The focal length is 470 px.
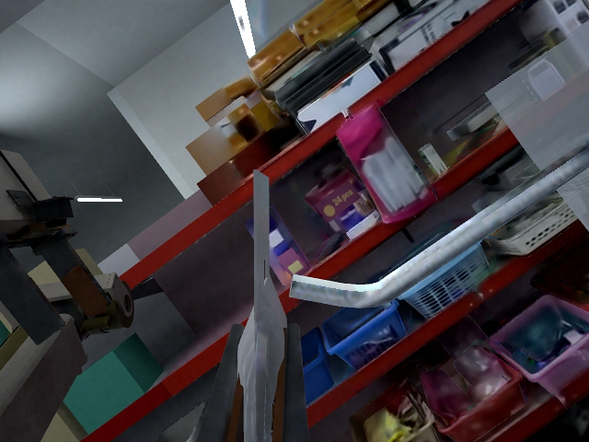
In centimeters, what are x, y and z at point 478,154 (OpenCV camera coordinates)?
(51.1, -18.6, 130.4)

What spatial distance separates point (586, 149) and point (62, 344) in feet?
1.823

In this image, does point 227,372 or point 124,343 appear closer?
point 227,372

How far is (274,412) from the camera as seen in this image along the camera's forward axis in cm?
12.1

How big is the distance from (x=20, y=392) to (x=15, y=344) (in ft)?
0.289

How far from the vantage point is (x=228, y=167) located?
4.855 ft

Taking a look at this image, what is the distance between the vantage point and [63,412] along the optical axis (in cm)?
141.5

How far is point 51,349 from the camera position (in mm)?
517

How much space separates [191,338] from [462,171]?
1.197m

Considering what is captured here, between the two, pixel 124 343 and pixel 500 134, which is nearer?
pixel 500 134

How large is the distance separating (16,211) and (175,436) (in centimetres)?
151.9

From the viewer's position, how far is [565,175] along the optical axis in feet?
0.477

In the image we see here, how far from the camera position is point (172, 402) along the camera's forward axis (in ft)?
6.150

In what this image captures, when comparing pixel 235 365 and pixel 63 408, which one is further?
pixel 63 408

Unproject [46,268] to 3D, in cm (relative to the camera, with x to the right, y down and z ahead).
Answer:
(-71.9, 13.7, 137.7)

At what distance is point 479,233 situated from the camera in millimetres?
148

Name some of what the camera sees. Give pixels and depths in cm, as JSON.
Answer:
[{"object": "grey metal bar", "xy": [370, 297], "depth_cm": 15.2}]

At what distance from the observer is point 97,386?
138.8 cm
